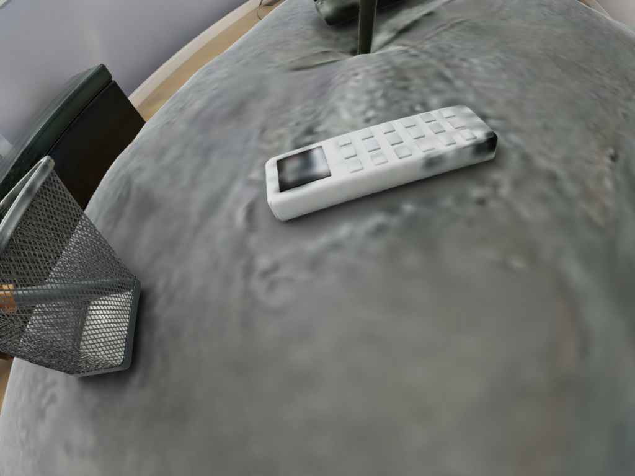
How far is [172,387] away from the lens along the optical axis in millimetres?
140

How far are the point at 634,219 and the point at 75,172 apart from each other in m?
1.382

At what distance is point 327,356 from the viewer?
0.122 m

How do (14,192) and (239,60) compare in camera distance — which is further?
(239,60)

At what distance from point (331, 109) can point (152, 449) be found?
0.836ft

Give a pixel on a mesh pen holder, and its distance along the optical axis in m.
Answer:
(90, 341), 0.170 m

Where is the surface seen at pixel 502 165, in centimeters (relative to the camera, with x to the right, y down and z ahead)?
(11.0, -4.3, 15.3)

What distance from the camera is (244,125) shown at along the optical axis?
24.4cm

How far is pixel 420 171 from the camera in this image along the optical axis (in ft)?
0.518

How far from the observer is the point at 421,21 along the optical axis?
0.906ft

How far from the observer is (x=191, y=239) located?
7.86 inches

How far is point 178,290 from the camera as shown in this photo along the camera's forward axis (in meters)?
0.182

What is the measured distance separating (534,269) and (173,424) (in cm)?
19.5

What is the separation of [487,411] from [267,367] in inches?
3.87

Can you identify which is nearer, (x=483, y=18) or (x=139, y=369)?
(x=139, y=369)

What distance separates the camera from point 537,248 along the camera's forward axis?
4.70 inches

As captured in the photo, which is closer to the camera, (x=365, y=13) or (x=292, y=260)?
(x=292, y=260)

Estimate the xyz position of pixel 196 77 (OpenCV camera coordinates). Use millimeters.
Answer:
(-154, -206, 326)
